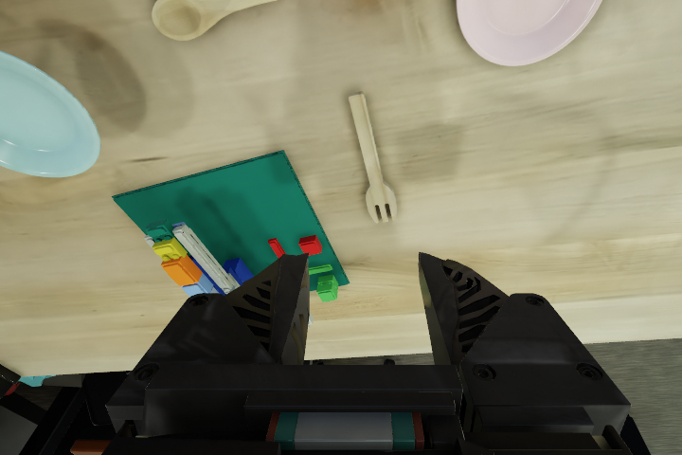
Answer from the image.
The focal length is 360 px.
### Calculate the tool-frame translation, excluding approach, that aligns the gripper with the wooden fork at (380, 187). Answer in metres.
Move the gripper 0.012 m to the right and 0.013 m up.

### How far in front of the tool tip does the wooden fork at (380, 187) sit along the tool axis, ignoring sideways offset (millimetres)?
116 mm more.

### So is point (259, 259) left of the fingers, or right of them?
Left for point (259, 259).

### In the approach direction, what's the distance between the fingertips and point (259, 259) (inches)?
5.9 in in the pointing direction.

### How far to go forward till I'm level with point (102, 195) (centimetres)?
13.4 cm forward.

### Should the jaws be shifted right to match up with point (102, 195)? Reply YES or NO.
NO

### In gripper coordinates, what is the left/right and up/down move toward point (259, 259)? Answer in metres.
The alignment correction needed for point (259, 259) in gripper coordinates is 0.102 m to the left and 0.068 m down.

